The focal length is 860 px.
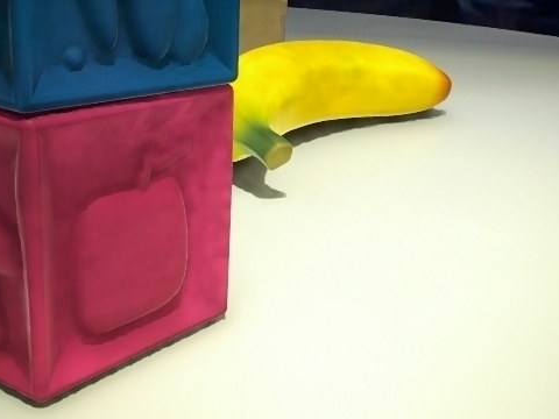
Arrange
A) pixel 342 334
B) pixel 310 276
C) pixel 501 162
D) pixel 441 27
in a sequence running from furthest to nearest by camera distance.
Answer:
pixel 441 27
pixel 501 162
pixel 310 276
pixel 342 334

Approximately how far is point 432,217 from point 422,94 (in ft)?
0.477

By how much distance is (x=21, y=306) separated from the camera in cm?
16.0

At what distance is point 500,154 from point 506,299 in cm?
15.5

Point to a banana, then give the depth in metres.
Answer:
[289,80], 0.332 metres

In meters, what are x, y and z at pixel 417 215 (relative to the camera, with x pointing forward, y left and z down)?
(0.276, -0.044, 0.002)

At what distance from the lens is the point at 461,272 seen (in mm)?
231

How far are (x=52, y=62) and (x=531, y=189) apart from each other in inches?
8.26

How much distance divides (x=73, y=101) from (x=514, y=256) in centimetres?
14.4

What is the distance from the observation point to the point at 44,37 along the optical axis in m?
0.146

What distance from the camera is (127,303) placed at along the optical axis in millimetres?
172

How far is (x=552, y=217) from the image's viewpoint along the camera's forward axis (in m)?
0.281

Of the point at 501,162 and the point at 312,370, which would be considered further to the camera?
the point at 501,162

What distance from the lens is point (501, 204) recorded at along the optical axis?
11.50 inches

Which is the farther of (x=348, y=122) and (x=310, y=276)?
(x=348, y=122)

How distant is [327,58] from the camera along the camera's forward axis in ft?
1.193

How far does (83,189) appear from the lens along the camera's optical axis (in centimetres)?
15.9

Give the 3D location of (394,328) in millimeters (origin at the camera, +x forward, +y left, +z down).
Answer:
(197, -26, 27)
